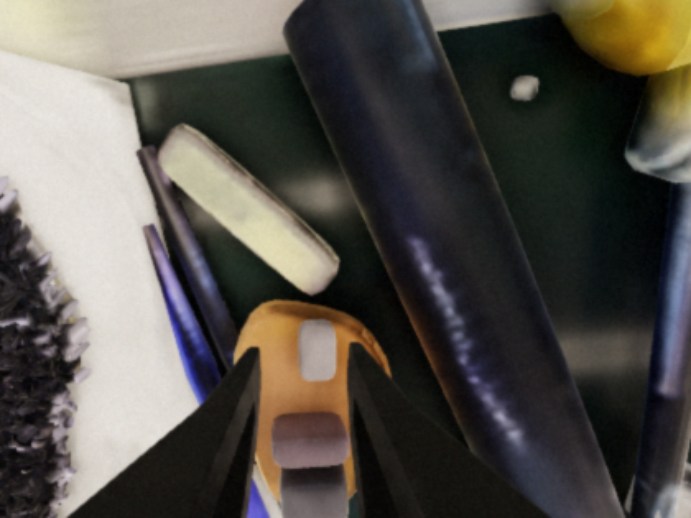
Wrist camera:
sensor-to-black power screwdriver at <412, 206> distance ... 10.5 cm.
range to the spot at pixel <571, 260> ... 15.4 cm.
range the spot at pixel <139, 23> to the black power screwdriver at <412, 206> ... 10.6 cm.
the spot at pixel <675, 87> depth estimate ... 12.0 cm.
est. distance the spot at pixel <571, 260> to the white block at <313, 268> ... 9.2 cm.
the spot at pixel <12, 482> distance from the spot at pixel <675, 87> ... 25.3 cm.
